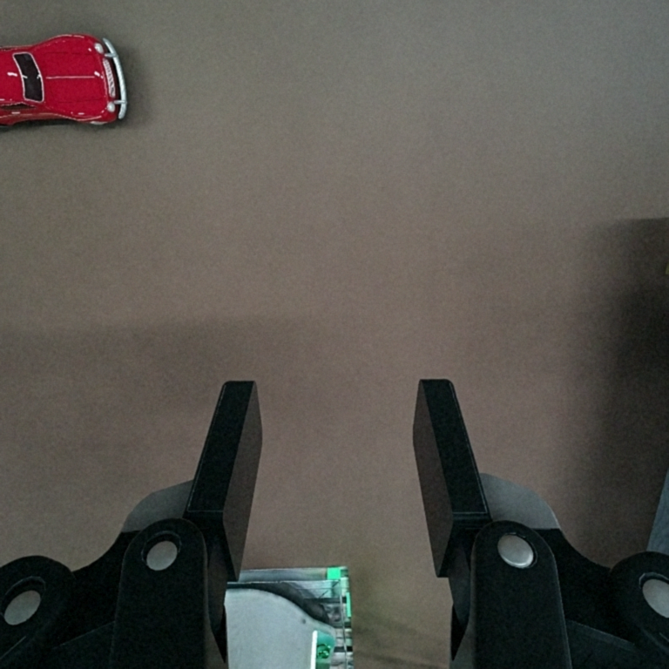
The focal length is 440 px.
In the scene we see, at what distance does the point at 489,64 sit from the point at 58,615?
0.334 m

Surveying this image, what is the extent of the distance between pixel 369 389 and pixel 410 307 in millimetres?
79

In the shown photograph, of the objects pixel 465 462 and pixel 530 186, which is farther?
pixel 530 186

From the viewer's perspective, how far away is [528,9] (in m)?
0.270

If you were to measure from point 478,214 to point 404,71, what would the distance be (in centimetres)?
10.6

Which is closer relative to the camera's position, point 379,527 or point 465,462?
point 465,462

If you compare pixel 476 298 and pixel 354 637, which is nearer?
pixel 476 298

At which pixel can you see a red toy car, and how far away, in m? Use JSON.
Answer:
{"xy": [60, 76], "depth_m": 0.260}

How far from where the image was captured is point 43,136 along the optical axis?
30.0 centimetres

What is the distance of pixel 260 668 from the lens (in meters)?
0.390

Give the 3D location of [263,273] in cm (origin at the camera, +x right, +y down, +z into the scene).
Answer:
(-5.4, -4.6, 33.5)

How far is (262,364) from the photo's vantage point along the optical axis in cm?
36.5

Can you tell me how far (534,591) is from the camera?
0.062m

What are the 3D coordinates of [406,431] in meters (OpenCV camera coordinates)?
(0.063, 0.085, 0.388)

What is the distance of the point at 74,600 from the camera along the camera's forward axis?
0.064 m

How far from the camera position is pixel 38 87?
0.260 meters

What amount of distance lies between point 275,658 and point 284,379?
0.851 ft

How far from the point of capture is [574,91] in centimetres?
28.7
